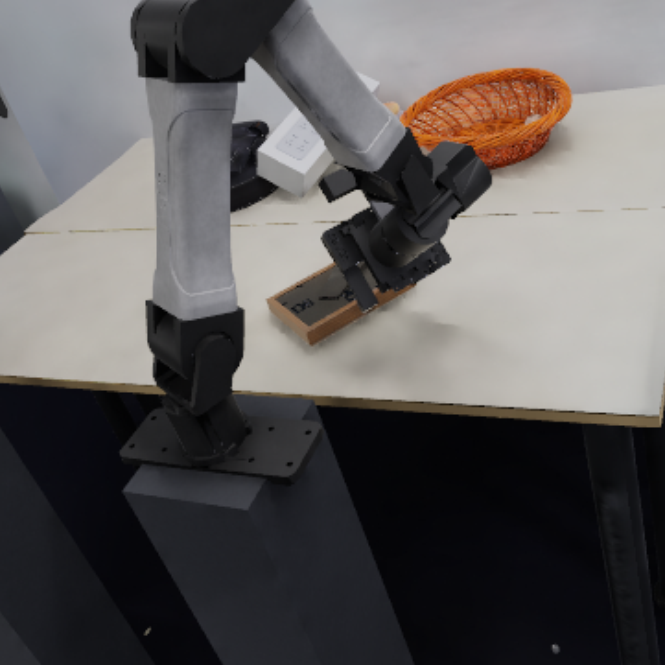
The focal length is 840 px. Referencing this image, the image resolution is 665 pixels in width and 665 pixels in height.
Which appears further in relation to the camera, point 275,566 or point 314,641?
point 314,641

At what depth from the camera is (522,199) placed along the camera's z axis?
1.24 meters

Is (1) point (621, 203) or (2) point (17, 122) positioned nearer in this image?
(1) point (621, 203)

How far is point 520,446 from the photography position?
6.278 ft

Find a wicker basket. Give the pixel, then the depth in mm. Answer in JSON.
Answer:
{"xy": [496, 142], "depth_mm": 1258}

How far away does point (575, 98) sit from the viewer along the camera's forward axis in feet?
4.85

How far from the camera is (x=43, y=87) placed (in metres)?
2.01

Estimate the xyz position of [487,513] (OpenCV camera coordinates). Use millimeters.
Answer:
(325, 378, 1789)

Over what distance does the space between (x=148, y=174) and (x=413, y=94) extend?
0.58 metres

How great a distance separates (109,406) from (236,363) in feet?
3.80

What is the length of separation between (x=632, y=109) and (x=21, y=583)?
1.18 m

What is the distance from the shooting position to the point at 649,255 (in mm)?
1043

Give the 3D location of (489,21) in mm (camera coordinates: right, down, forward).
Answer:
(281, -559, 1488)

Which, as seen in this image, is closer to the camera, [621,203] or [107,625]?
[621,203]

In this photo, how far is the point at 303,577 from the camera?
816 mm

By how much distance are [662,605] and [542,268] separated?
2.486ft

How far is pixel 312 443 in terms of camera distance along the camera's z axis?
76.4 cm

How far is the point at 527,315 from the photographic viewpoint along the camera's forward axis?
101.3 cm
